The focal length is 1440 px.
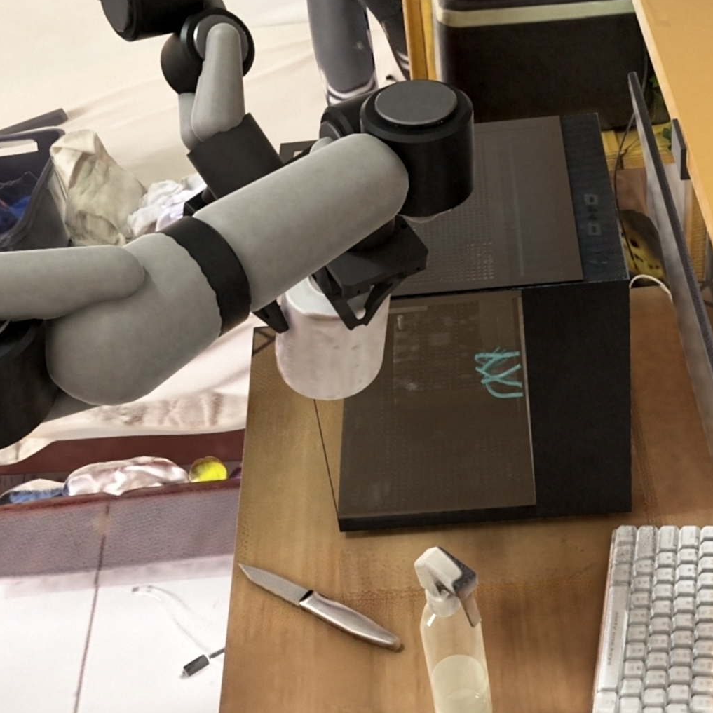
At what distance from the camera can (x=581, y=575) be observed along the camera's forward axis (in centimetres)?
133.9

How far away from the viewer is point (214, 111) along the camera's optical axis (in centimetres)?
102.7

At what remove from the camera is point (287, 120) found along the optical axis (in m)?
2.425

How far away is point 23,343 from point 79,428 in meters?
1.563

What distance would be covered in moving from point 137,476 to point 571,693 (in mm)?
1178

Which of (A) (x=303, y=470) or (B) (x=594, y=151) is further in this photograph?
(A) (x=303, y=470)

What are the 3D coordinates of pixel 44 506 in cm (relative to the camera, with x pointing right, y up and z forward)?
(-49.6, -23.8, 228.7)

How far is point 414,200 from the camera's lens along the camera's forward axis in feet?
2.675

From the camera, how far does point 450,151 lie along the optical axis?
2.621 feet

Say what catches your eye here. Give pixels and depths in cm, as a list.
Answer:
- silver knife [324, 611]: 133.1 cm
- black monitor [699, 348]: 85.0 cm
- black pc case [470, 399]: 128.9 cm

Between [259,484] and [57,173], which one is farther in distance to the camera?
[57,173]

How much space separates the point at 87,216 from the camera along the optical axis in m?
2.159

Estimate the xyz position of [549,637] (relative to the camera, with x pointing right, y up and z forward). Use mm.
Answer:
(173, -252, 1289)

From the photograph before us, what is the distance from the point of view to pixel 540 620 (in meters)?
1.305

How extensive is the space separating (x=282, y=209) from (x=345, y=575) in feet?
2.260

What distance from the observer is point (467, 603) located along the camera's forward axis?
1.116 meters

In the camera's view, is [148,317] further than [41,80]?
No

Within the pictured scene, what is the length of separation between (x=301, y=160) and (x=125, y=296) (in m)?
0.142
